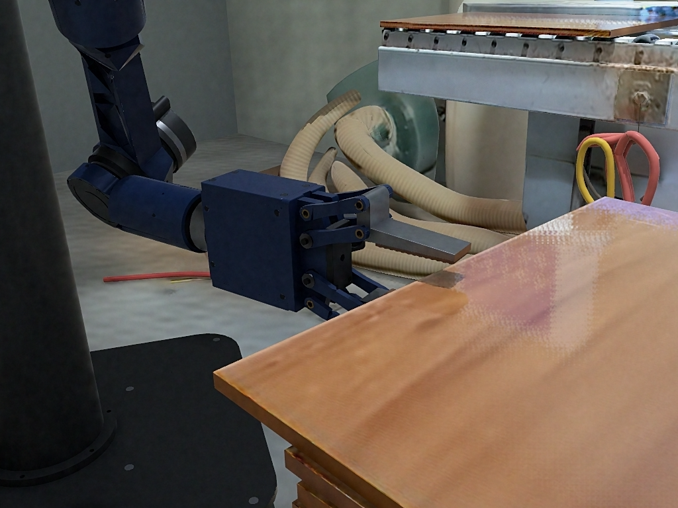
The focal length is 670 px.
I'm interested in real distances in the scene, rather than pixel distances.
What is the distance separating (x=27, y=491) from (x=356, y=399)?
761mm

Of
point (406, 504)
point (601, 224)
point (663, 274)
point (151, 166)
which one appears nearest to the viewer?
point (406, 504)

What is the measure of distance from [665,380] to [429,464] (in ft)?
0.399

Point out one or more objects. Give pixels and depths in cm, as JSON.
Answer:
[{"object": "brown wood panel", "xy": [305, 471], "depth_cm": 26.1}]

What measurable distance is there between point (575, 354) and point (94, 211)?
17.40 inches

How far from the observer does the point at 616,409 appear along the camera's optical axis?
0.274 metres

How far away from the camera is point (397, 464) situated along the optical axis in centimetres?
24.6

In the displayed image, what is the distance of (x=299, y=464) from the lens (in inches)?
10.37

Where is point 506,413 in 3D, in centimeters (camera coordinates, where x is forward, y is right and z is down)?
(27.3, 6.8, 6.5)

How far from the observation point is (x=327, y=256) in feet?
1.429

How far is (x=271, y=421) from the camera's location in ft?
0.913

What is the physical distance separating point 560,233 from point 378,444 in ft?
0.853

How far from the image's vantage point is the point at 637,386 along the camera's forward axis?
0.289m

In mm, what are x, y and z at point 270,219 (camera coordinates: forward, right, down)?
(442, -45, -22)

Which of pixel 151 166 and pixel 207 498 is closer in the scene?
pixel 151 166

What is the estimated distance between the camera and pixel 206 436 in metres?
0.965

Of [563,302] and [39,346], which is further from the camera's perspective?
[39,346]

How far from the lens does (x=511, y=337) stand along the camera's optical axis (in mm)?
331
